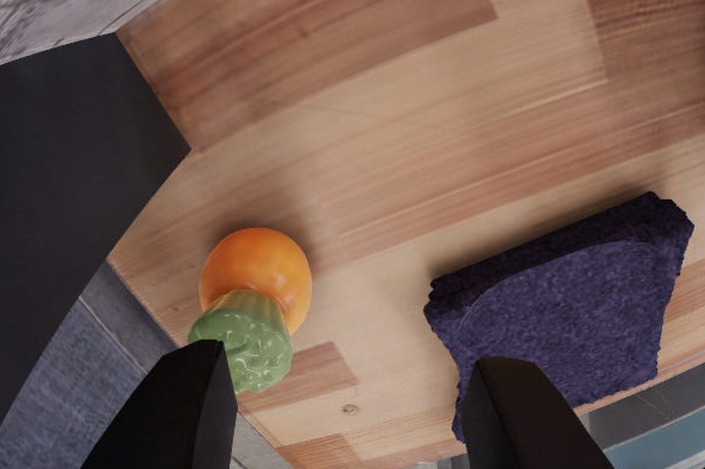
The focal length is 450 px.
> What distance lies between the purple cloth located at (623, 265) and the tips of the gripper in meters?
About 0.108m from the purple cloth located at (623, 265).
> Robot, is the spot at pixel (491, 346) under 0.2m from your finger tips?
yep
> What's the distance from the claw tips to the spot at pixel (642, 278) in meters?
Around 0.118m, I'd say.
> If the end effector travels 0.1m straight along where it's pointed, does it stop short of the spot at pixel (591, 268)?
nope
